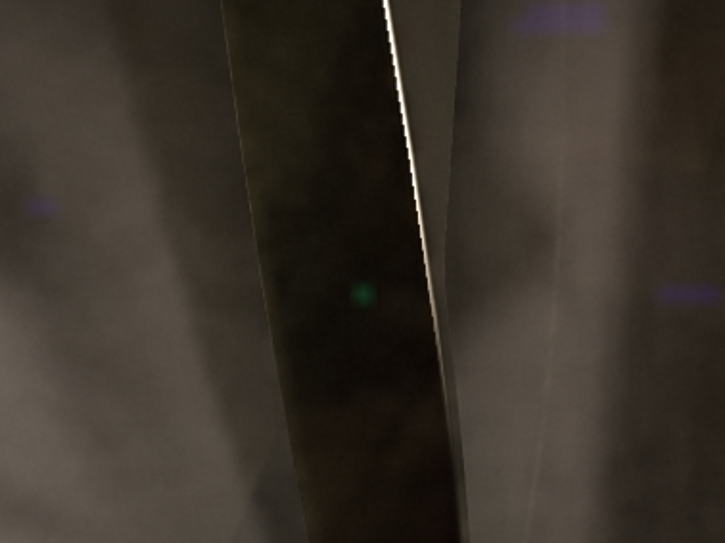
Between the spot at [488, 417] and the spot at [641, 194], the more distant from the lens is the spot at [488, 417].
The distance from the camera to the spot at [6, 344] is 13 cm.
The spot at [242, 210] has a depth from the camera of 10 cm.
The camera sees the spot at [112, 392] at a depth of 13 cm.
